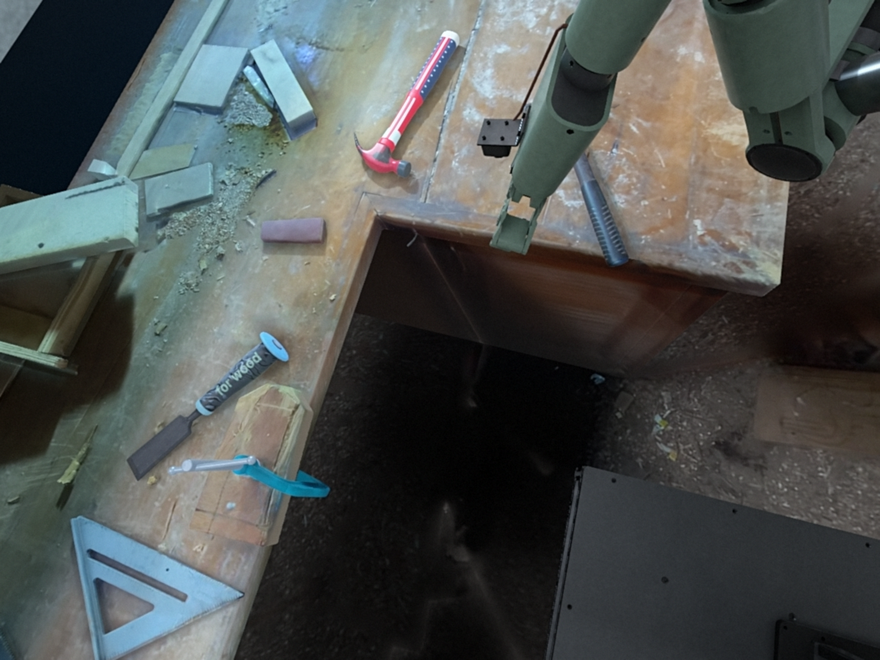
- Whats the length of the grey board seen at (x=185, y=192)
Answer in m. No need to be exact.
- 0.12m
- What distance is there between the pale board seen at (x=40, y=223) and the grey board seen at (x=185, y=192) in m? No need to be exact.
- 0.20m
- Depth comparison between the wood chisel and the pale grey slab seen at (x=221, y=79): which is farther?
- the pale grey slab
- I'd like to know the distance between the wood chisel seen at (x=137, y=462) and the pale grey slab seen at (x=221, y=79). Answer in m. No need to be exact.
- 0.66m
